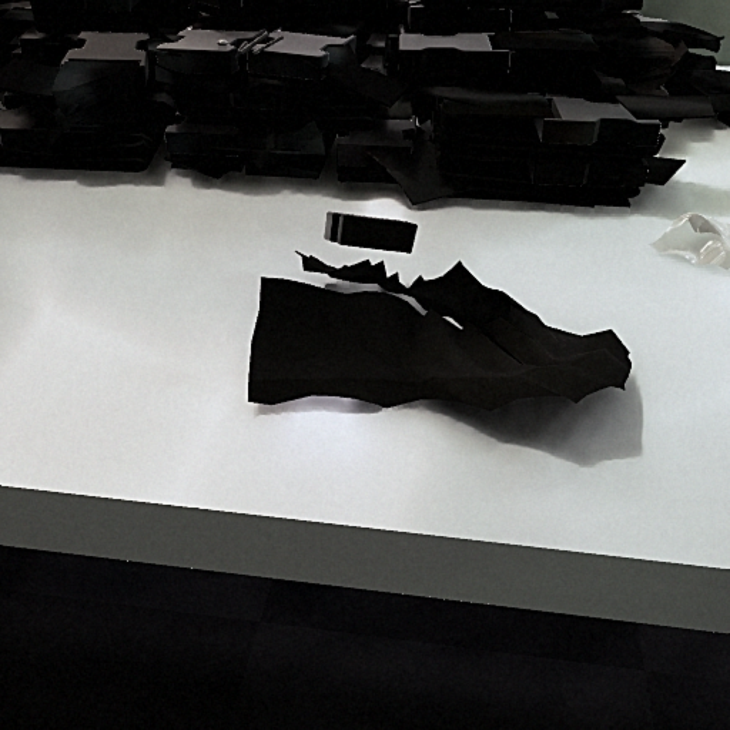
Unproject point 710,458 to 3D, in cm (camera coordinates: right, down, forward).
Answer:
(11.3, 3.1, 29.8)

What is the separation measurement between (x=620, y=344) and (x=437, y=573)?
0.411 ft

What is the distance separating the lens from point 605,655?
1181 millimetres

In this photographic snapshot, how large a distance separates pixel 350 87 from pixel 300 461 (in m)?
0.250

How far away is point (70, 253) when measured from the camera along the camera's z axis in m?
0.415

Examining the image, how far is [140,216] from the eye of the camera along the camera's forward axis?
45.4cm

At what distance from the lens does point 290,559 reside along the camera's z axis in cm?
27.5

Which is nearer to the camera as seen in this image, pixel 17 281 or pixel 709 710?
pixel 17 281

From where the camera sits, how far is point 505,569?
10.47 inches

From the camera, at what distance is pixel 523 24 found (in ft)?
1.821

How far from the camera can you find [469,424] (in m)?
0.310

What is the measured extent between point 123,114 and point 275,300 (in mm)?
222

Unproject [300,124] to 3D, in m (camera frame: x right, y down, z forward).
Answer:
(-0.036, -0.134, 0.510)

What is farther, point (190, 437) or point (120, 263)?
point (120, 263)

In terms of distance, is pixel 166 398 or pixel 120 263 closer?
pixel 166 398

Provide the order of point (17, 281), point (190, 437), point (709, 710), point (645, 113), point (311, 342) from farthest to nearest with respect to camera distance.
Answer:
point (709, 710)
point (645, 113)
point (17, 281)
point (311, 342)
point (190, 437)

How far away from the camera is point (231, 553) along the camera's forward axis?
0.910 feet

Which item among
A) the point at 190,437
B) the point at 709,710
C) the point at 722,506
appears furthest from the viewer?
the point at 709,710

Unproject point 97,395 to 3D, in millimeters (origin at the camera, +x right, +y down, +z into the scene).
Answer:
(-93, 11, 318)

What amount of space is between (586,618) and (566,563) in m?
1.042

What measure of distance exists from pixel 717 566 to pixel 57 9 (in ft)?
1.633

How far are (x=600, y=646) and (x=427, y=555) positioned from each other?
1019 millimetres

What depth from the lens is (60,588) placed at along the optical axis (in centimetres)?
125.0
